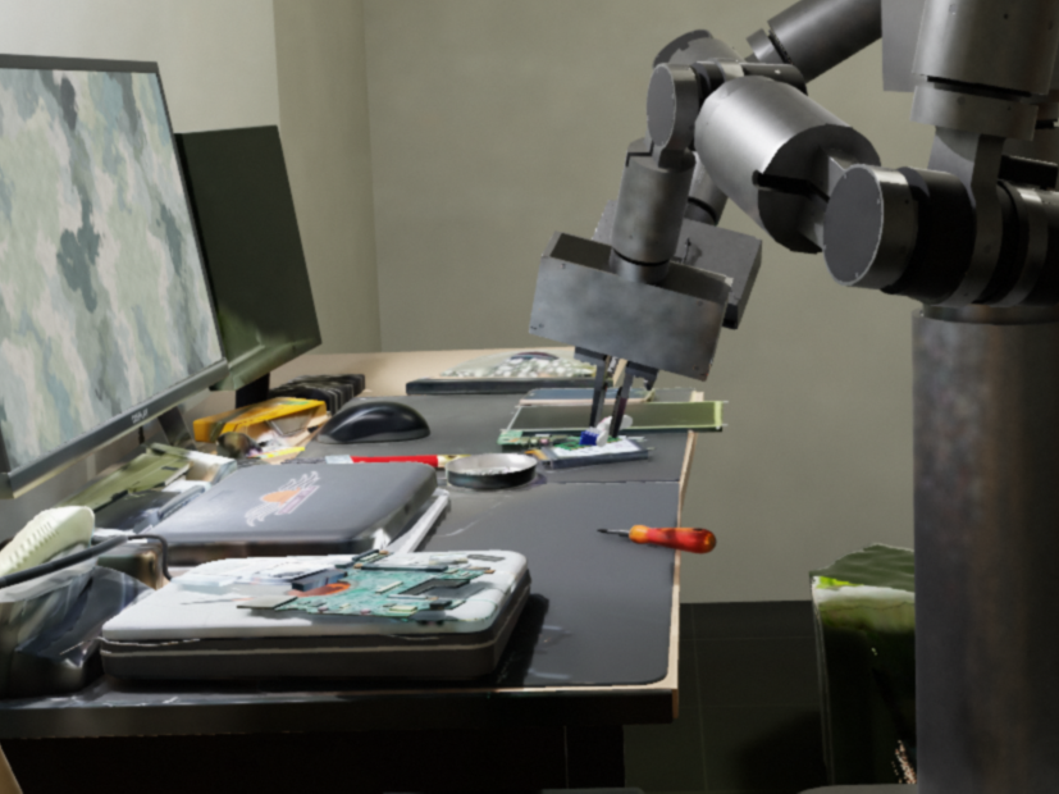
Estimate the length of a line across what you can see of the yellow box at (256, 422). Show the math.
Real size ~ 14.8 cm
Edges: (194, 440), (324, 404)
Size in the image = sqrt((324 - 194)**2 + (440 - 404)**2) = 135 px
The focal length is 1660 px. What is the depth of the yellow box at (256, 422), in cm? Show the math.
Depth = focal length * real size / size in the image = 1660 * 14.8 / 135 = 182.0 cm
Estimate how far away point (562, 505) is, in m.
1.53
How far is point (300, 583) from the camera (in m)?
1.14
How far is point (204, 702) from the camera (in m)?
1.07
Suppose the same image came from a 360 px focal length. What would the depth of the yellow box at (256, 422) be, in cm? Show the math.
Depth = focal length * real size / size in the image = 360 * 14.8 / 135 = 39.5 cm
